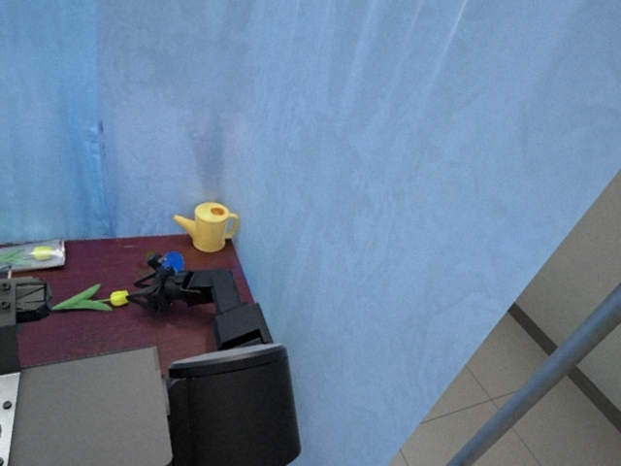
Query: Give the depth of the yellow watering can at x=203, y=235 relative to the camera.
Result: About 1192 millimeters.
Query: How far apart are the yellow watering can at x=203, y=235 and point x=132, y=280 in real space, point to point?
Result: About 229 millimeters.
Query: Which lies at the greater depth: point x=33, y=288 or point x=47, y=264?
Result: Point x=47, y=264.
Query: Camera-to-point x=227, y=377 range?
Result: About 359 millimeters.
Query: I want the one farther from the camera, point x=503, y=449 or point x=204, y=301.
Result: Point x=503, y=449.
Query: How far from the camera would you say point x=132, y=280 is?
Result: About 1075 millimeters.
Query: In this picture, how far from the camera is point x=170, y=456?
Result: About 305 millimeters.
